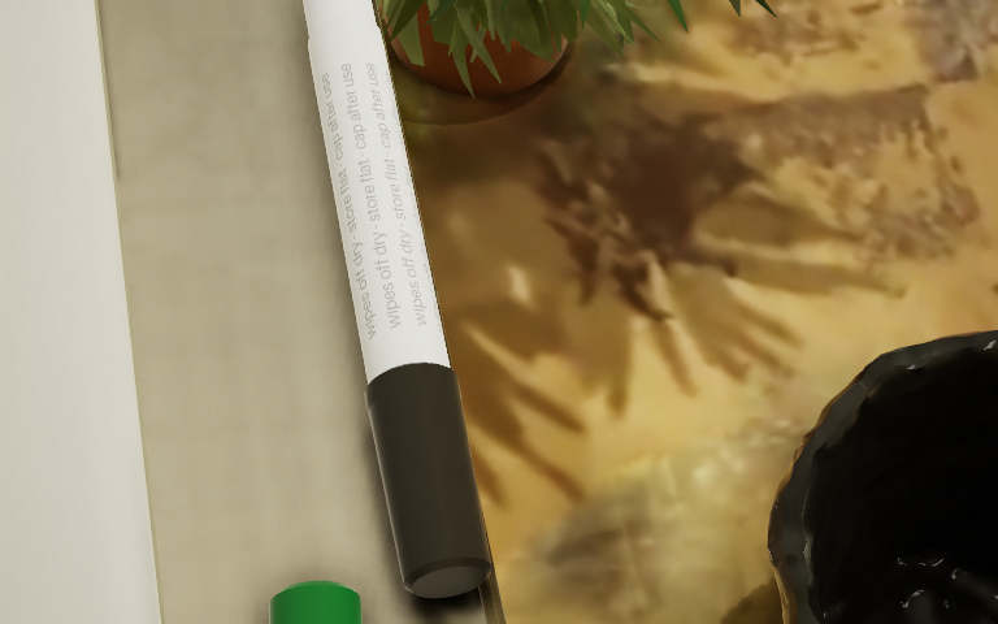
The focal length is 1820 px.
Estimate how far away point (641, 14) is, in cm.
145.7
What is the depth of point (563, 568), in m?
1.21
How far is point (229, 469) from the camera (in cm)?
33.9
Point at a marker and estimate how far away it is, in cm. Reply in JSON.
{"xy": [365, 222], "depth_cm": 34.9}
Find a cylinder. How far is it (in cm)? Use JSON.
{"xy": [413, 442], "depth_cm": 32.5}
